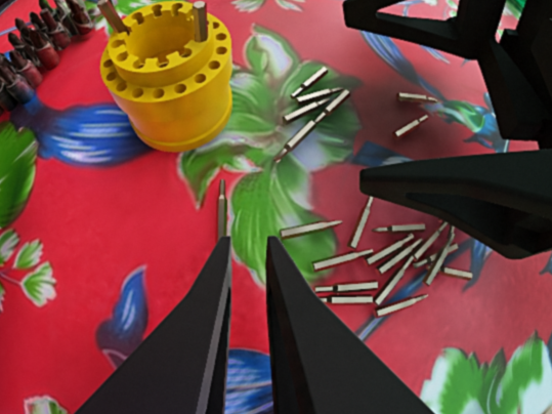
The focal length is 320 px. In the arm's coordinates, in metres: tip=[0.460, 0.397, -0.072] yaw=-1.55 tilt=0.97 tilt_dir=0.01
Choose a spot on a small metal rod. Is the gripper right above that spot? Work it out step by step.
Small metal rod: at (223, 223)
Spot straight below the gripper: (247, 258)
Offset right in the picture ≈ -0.010 m
Offset up in the picture ≈ 0.013 m
Picture right, in the arm's axes = (cos(yaw), sin(yaw)) = (cos(-1.55), sin(-1.55)) = (0.021, -1.000)
Picture up, in the arm's axes = (-sin(yaw), cos(yaw)) = (1.000, 0.021)
Move = offset right × picture right + offset up × picture up = -0.010 × (0.021, -1.000) + 0.013 × (1.000, 0.021) = (0.013, 0.010) m
New position = tip + move = (0.460, 0.397) + (0.013, 0.010) = (0.473, 0.407) m
Distance to move = √(0.013² + 0.010²) = 0.016 m
Lined up (within 0.02 m)? 0.016 < 0.02, so yes
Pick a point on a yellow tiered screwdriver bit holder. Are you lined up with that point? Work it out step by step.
Yellow tiered screwdriver bit holder: at (178, 73)
Spot straight below the gripper: (247, 258)
Offset right in the picture ≈ -0.024 m
Offset up in the picture ≈ 0.054 m
Picture right, in the arm's axes = (cos(yaw), sin(yaw)) = (cos(-1.55), sin(-1.55)) = (0.021, -1.000)
Picture up, in the arm's axes = (-sin(yaw), cos(yaw)) = (1.000, 0.021)
Move = offset right × picture right + offset up × picture up = -0.024 × (0.021, -1.000) + 0.054 × (1.000, 0.021) = (0.053, 0.025) m
New position = tip + move = (0.460, 0.397) + (0.053, 0.025) = (0.513, 0.422) m
Distance to move = √(0.053² + 0.025²) = 0.059 m
Lined up (within 0.02 m)? 0.059 ≥ 0.02, so no
